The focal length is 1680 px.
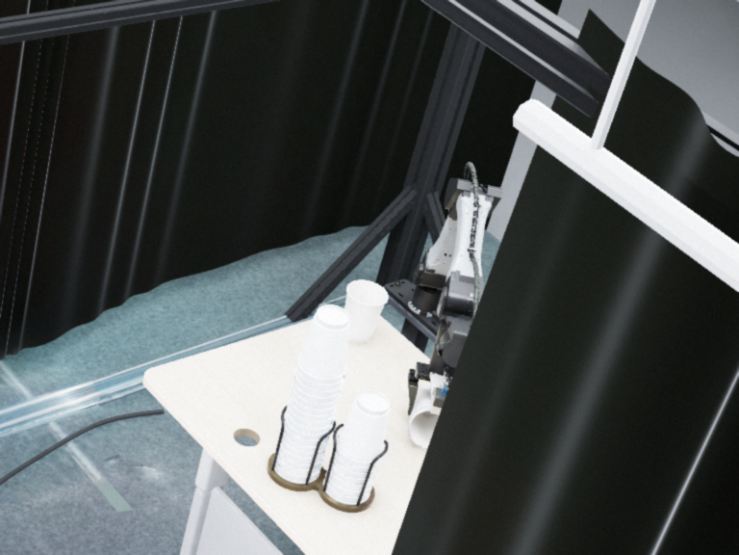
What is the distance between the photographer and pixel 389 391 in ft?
11.10

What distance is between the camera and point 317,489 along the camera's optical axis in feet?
10.10

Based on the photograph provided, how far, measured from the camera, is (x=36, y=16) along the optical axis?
3.45m

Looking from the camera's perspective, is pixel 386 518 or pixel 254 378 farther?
pixel 254 378

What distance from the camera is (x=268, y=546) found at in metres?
3.37

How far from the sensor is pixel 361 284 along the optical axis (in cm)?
349.5

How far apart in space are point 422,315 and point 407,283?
0.12 m

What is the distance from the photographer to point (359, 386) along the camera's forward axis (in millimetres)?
3374

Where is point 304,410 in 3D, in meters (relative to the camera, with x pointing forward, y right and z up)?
(2.979, -0.115, -0.237)

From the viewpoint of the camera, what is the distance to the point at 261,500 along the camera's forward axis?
3028mm

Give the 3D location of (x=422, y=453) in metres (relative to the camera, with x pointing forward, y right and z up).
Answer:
(3.247, 0.103, -0.340)

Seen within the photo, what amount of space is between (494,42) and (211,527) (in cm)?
229.8

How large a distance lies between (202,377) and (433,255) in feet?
1.86

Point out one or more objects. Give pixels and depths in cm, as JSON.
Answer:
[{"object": "dark brown double cup holder", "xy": [320, 490], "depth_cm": 306.5}]

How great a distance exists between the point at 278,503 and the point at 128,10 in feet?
3.86

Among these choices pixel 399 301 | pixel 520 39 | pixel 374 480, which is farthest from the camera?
pixel 399 301

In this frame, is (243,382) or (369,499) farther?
(243,382)

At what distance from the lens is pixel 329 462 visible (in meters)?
3.03
